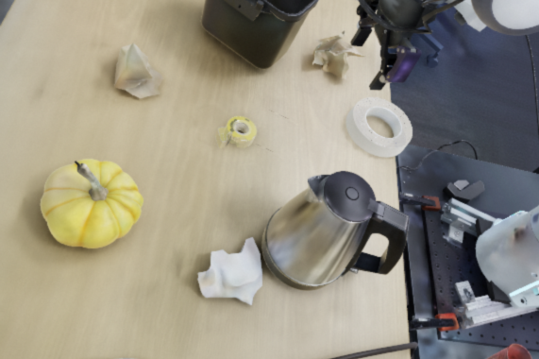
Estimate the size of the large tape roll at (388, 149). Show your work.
Real size: about 13.1 cm
Opposite edges: (356, 104), (403, 151)
Size in the image = sqrt((403 - 356)^2 + (151 - 104)^2) = 66 px
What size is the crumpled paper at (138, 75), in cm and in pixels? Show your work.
Real size: about 7.8 cm
Opposite edges: (136, 96), (142, 51)
Size in the image = sqrt((142 - 136)^2 + (96 - 51)^2) = 45 px
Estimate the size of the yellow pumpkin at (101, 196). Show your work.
Real size: about 12.4 cm
Opposite edges: (47, 224), (133, 181)
Size in the image = sqrt((133 - 47)^2 + (224 - 181)^2) = 96 px
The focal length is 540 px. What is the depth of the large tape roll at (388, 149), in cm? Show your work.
Distance = focal length * real size / size in the image = 540 * 13.1 / 66 = 107.2 cm
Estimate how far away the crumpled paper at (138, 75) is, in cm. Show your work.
Distance = focal length * real size / size in the image = 540 * 7.8 / 45 = 93.6 cm
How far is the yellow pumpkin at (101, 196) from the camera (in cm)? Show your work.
Distance = focal length * real size / size in the image = 540 * 12.4 / 96 = 69.8 cm
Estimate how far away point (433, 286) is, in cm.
103.8
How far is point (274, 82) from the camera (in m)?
1.05
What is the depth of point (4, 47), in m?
0.88
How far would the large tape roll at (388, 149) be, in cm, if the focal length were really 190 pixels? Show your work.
Distance = focal length * real size / size in the image = 190 * 13.1 / 66 = 37.7 cm
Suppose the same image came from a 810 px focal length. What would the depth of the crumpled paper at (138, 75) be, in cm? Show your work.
Distance = focal length * real size / size in the image = 810 * 7.8 / 45 = 140.4 cm
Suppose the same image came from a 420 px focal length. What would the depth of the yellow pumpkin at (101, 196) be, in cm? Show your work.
Distance = focal length * real size / size in the image = 420 * 12.4 / 96 = 54.2 cm
